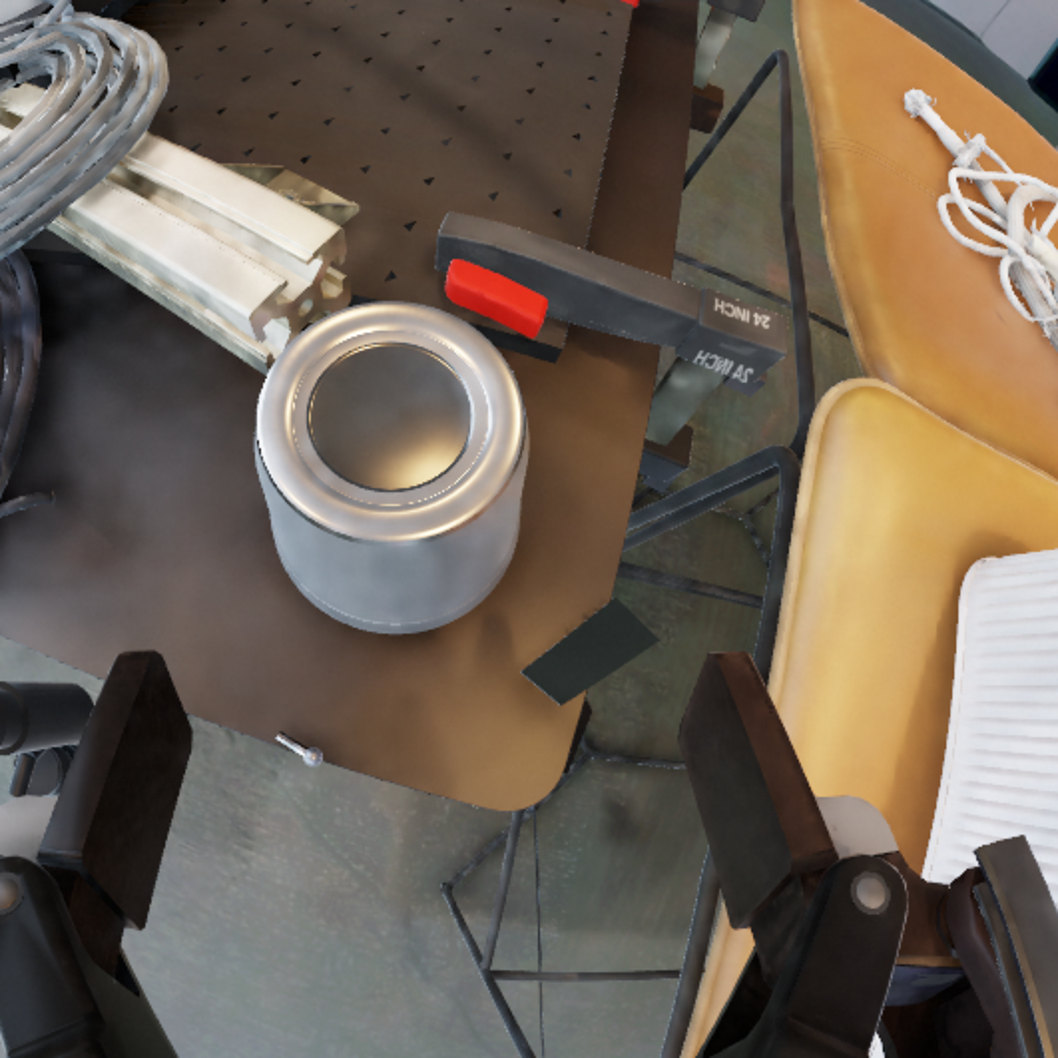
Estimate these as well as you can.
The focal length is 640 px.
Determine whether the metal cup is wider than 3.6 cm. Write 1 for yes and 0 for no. 1
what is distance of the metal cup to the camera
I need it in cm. 13.0 cm
